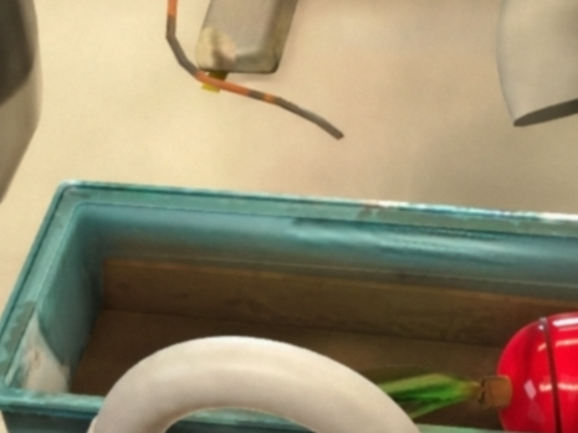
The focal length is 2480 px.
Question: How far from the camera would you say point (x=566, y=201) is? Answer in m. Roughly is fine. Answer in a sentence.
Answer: The distance between the lens and point (x=566, y=201) is 1.9 m.

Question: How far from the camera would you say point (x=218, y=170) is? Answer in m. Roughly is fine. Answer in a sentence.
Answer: The distance between the lens and point (x=218, y=170) is 2.0 m.

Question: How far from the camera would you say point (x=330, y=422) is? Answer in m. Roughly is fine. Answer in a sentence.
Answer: The distance between the lens and point (x=330, y=422) is 0.7 m.

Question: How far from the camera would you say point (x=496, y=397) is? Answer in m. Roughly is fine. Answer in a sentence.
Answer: The distance between the lens and point (x=496, y=397) is 0.7 m.

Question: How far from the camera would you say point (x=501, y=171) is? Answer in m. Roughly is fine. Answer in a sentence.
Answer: The distance between the lens and point (x=501, y=171) is 1.9 m.

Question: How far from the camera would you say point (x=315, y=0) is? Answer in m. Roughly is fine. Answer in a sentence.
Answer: The distance between the lens and point (x=315, y=0) is 2.1 m.

